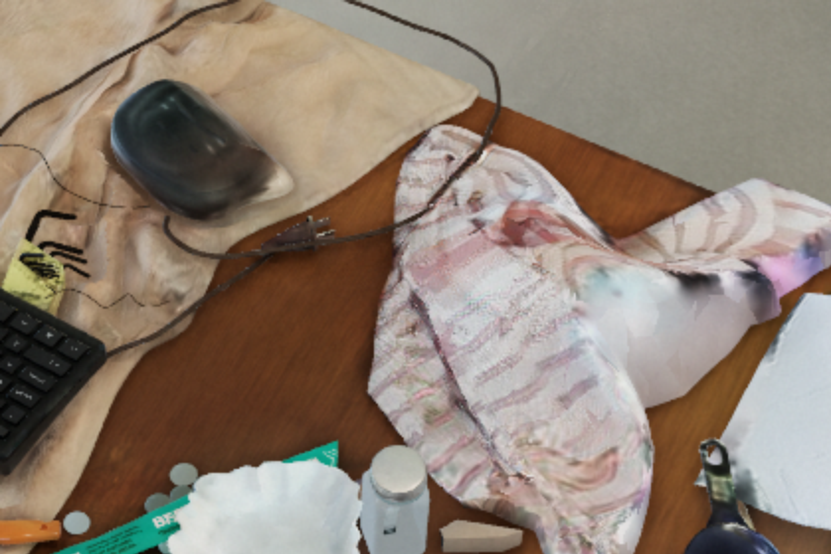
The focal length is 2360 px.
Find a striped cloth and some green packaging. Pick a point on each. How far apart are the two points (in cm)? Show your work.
Striped cloth: pixel (598, 321), depth ~ 188.7 cm
Green packaging: pixel (131, 535), depth ~ 180.8 cm
Difference in the image plane ~ 39.4 cm
Depth difference = 188.7 - 180.8 = 7.9 cm
Total distance = sqrt(difference in the image plane**2 + depth difference**2) = sqrt(39.4**2 + 7.9**2) = 40.2 cm
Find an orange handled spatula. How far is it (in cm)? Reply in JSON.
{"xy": [40, 527], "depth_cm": 180.3}
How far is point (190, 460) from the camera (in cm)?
187.0
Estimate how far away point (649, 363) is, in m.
1.927
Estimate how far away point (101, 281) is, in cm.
192.5
